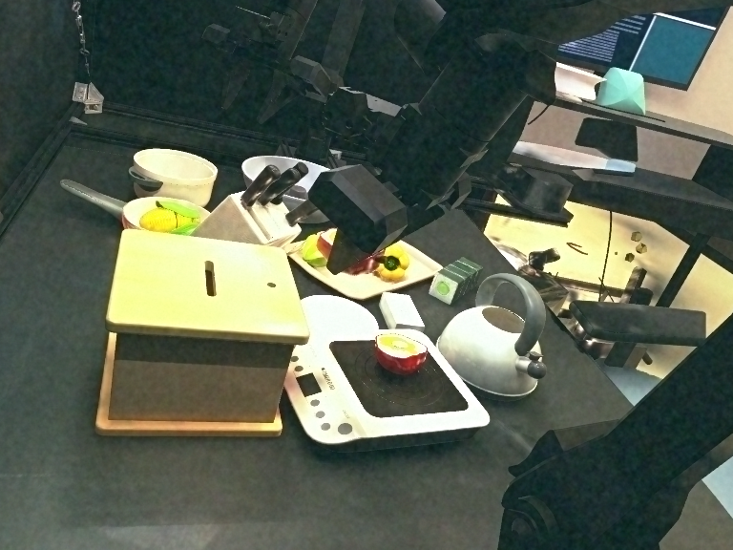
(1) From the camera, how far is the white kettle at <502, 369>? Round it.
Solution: Maybe 0.63m.
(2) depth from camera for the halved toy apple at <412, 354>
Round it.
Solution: I'd estimate 0.57m.
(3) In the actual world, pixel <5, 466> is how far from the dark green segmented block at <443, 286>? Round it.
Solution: Roughly 0.56m in a straight line.
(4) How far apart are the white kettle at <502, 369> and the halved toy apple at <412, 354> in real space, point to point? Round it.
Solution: 0.12m or so.
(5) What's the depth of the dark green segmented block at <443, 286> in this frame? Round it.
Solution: The depth is 0.82m.
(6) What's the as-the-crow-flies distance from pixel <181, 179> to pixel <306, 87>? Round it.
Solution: Roughly 0.22m in a straight line.
